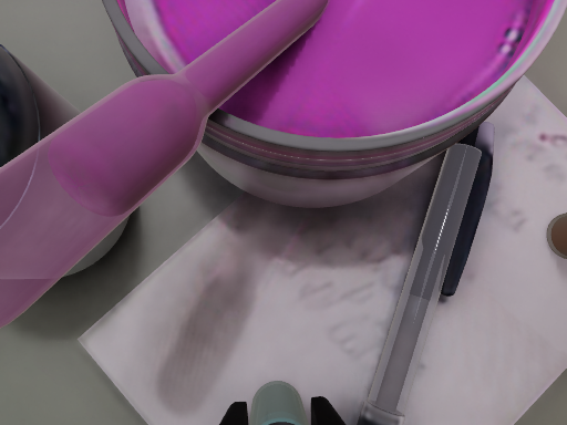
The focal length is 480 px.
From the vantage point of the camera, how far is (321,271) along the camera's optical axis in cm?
14.5

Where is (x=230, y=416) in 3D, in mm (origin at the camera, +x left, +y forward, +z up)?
(10, 92, -39)

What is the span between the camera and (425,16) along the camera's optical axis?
0.327 feet

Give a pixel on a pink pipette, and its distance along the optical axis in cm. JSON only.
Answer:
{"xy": [41, 208], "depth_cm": 5.2}

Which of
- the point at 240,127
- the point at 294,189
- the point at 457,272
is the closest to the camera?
the point at 240,127

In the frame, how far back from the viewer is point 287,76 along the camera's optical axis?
97 mm

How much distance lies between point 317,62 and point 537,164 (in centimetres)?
9.1

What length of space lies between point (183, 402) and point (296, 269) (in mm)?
50

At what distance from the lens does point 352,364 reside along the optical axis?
0.464ft

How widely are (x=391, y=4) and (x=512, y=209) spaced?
8.1 cm

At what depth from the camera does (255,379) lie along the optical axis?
140 mm

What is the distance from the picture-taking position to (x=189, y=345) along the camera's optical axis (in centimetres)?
14.1

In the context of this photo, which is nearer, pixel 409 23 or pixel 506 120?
pixel 409 23

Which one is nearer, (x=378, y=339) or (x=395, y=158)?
(x=395, y=158)

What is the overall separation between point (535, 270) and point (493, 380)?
35 mm

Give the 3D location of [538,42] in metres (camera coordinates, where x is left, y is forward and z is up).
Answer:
(-0.045, 0.086, 0.030)

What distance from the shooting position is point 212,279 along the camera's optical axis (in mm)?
144

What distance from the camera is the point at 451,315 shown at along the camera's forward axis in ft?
0.47
